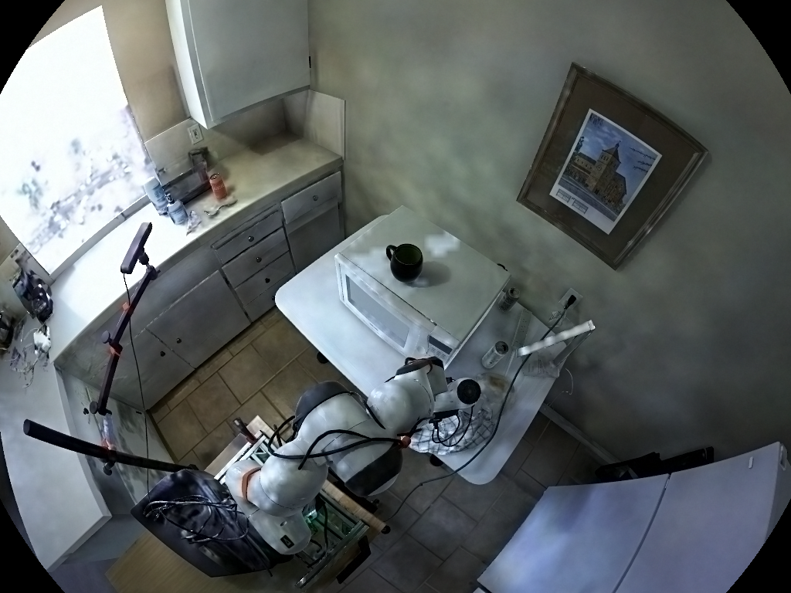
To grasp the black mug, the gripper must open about 10 centimetres.
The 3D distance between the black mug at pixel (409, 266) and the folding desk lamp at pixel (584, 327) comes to 64 centimetres.
